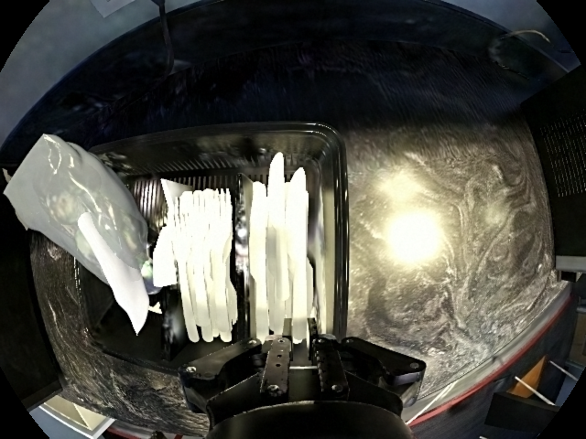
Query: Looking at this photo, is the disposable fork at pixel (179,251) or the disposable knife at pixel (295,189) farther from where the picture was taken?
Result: the disposable fork
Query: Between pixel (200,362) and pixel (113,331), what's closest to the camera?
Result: pixel (200,362)
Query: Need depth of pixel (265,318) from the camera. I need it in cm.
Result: 20.6 centimeters
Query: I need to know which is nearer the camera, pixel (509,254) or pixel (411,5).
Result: pixel (411,5)
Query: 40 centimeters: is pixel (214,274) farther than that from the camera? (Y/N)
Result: N
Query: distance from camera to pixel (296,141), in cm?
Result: 19.6 centimeters
